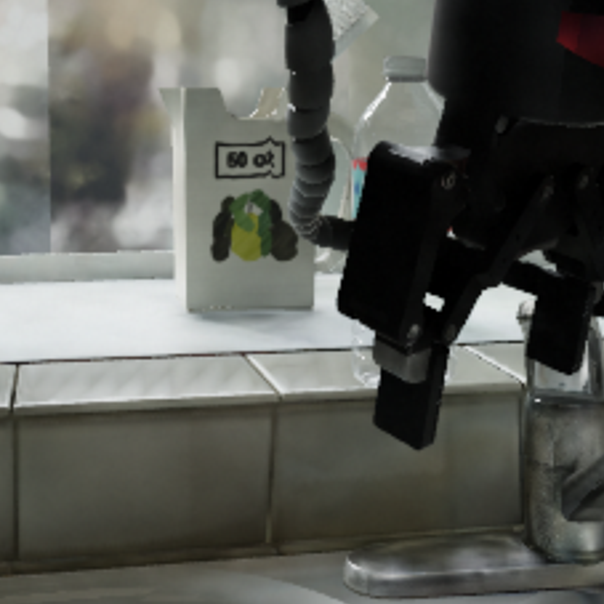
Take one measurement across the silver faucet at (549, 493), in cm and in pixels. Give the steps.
Physical size ~ 10.4 cm
Endpoints: (539, 394), (560, 590)
Size in pixels = sqrt((560 - 539)**2 + (590 - 394)**2) = 197 px
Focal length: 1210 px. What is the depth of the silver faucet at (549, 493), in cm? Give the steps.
Depth = focal length * physical size / size in pixels = 1210 * 10.4 / 197 = 63.9 cm
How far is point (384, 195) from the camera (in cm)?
37.3
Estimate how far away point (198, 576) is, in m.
0.671
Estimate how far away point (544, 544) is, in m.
0.662
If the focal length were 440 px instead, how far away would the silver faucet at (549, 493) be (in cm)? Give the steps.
Depth = focal length * physical size / size in pixels = 440 * 10.4 / 197 = 23.2 cm
